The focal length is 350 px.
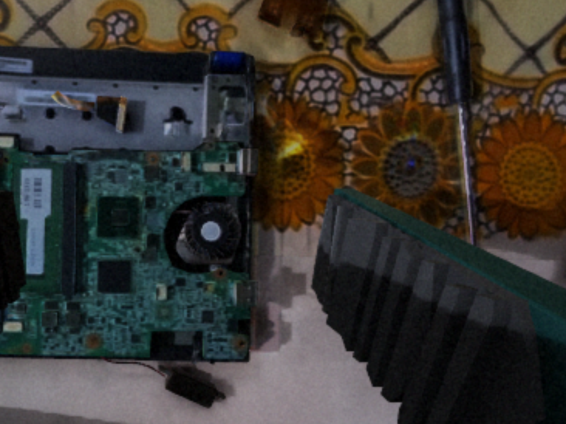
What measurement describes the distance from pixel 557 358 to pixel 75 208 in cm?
17.8

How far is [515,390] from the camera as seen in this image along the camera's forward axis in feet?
0.146

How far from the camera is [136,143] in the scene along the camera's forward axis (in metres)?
0.179

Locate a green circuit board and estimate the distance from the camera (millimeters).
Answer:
(82,211), 163 millimeters

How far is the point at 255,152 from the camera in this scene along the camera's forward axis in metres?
0.194

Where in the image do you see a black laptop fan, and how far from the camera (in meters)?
(204,243), 0.185 meters

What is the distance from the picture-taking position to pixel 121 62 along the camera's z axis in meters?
0.181

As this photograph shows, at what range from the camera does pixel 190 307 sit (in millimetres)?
183

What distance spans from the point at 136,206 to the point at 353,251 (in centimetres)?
13.9

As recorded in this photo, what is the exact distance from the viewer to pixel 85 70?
0.568ft

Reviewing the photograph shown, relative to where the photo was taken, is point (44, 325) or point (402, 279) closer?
point (402, 279)

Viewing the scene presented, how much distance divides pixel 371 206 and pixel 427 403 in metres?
0.032

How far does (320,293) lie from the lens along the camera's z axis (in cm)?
8.3

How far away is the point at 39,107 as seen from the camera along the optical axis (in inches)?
6.24

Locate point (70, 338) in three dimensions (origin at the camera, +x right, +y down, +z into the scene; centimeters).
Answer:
(-11.6, 6.9, 15.9)

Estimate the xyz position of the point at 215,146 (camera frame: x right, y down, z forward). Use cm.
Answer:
(-4.2, -3.6, 19.0)
